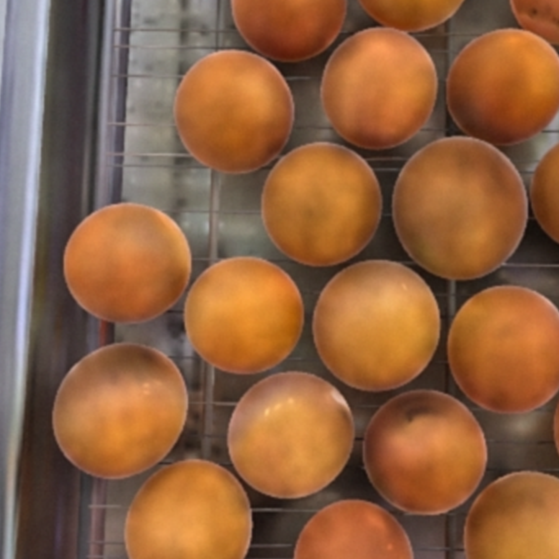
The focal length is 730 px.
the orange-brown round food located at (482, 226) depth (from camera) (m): 0.203
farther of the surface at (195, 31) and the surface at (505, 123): surface at (195, 31)
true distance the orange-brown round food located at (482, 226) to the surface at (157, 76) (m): 0.123
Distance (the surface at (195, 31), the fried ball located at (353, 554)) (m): 0.181
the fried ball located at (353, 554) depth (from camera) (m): 0.207
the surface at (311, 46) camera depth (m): 0.226
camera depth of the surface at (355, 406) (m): 0.241
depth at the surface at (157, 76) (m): 0.251
